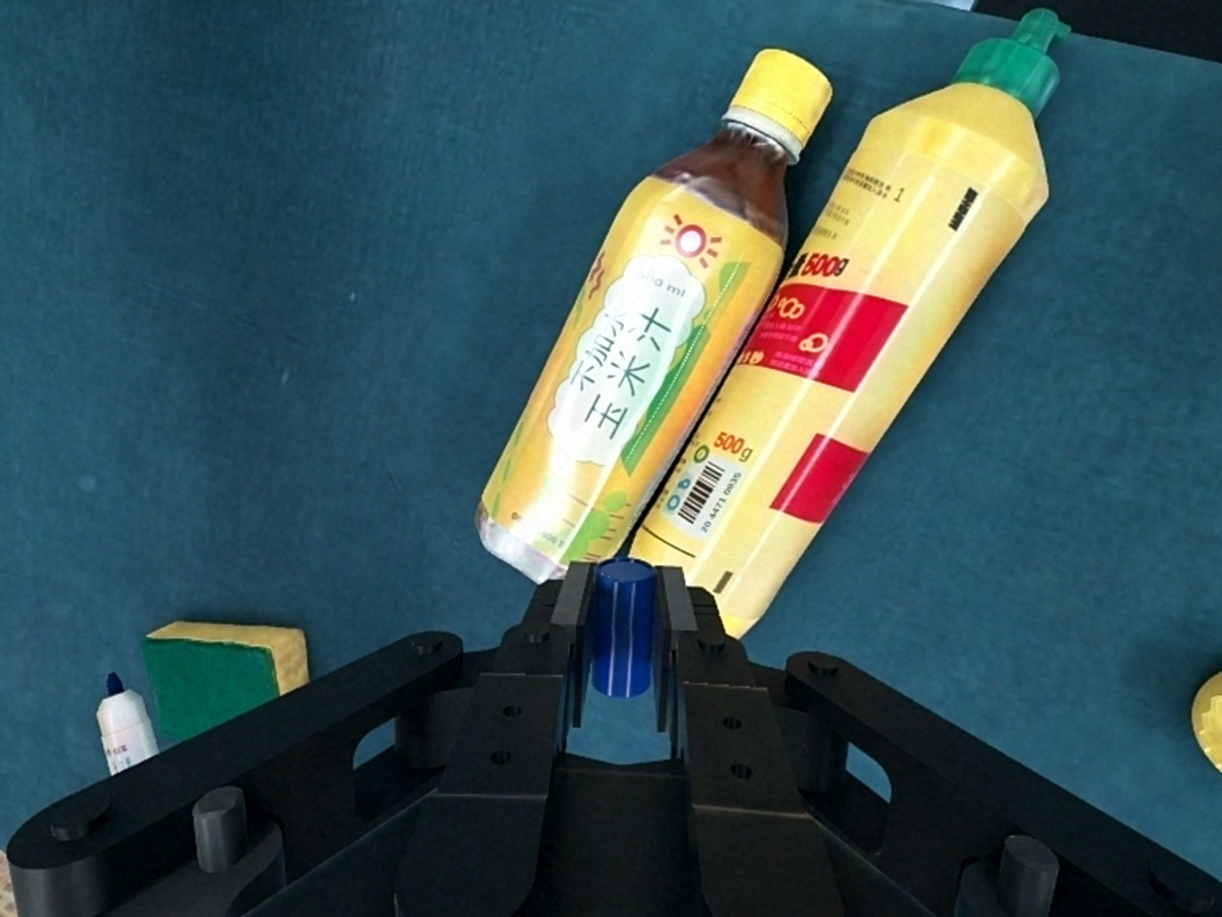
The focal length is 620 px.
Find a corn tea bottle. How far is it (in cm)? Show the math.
Position in the image: (723, 228)
Endpoints: (531, 579), (763, 114)
Apparent size = sqrt((763 - 531)^2 + (579 - 114)^2) = 520 px
Physical size: about 18.4 cm
Distance from the camera = focal length * physical size / apparent size = 620 * 18.4 / 520 = 21.9 cm
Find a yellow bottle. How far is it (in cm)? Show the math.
Position in the image: (890, 282)
Endpoints: (773, 298), (911, 393)
Apparent size = sqrt((911 - 773)^2 + (393 - 298)^2) = 168 px
Physical size: about 5.6 cm
Distance from the camera = focal length * physical size / apparent size = 620 * 5.6 / 168 = 20.7 cm
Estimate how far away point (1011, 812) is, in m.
0.07
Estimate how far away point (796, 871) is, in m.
0.06
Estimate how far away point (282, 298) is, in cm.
32.2
